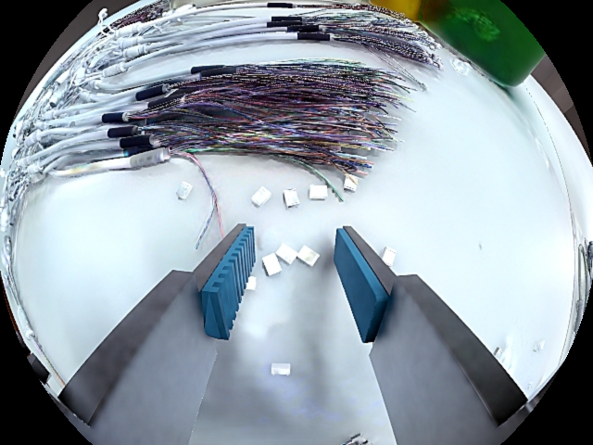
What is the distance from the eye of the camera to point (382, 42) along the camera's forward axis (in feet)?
0.451

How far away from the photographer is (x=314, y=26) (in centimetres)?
14.0

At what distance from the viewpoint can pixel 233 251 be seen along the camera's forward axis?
6.1cm

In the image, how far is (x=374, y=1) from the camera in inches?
7.48

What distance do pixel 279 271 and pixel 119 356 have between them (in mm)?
79

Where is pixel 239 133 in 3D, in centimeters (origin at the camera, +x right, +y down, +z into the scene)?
(-3.2, -5.1, 10.7)

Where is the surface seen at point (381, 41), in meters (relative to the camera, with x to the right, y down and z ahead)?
(0.083, -0.178, 0.137)

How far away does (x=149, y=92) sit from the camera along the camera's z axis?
107mm

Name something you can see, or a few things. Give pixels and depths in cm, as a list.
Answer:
- wire harness (232,78): 10.9 cm
- connector housing (275,266): 9.4 cm

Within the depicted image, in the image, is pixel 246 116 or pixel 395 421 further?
pixel 246 116

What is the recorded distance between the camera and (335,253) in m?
0.086

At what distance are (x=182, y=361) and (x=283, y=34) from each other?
0.773 ft

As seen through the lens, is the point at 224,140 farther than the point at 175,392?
Yes

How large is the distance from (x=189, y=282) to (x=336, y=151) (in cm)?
9.8

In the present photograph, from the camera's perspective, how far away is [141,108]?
11.0 centimetres

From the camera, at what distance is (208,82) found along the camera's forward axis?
0.368ft

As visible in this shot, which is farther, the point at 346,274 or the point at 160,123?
the point at 160,123

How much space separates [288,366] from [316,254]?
5.7cm
